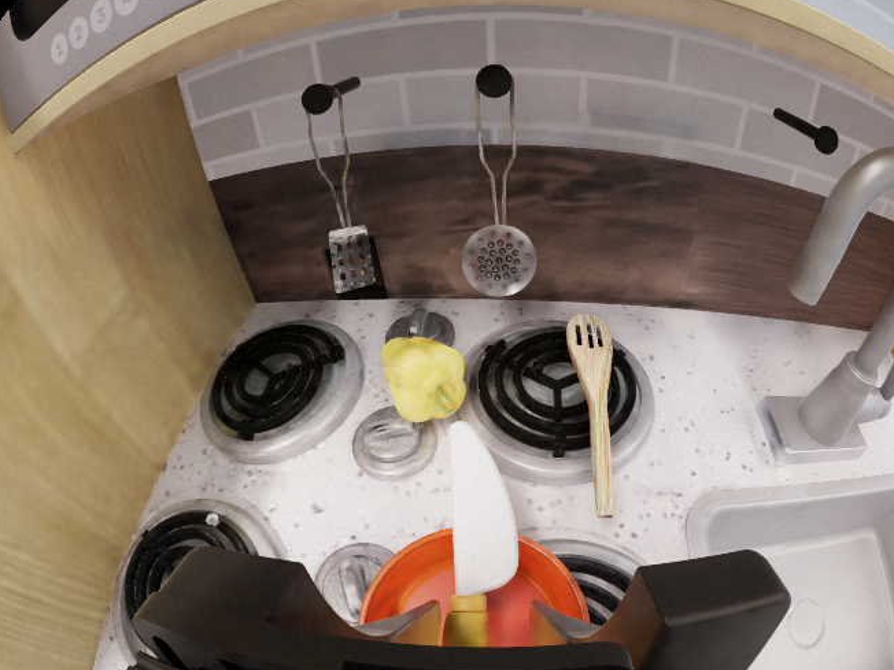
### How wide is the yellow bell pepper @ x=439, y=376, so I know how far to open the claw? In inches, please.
It's about 1.9in across.

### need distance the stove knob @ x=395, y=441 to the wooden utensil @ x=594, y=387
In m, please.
It comes to 0.124m.

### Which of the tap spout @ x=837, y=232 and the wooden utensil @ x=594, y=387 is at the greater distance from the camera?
The farther one is the wooden utensil.

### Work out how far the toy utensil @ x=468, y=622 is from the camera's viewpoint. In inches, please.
Looks like 5.5in.

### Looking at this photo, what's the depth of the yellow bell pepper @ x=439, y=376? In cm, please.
Estimated at 23.0cm.

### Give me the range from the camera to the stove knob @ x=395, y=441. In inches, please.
Roughly 9.4in.

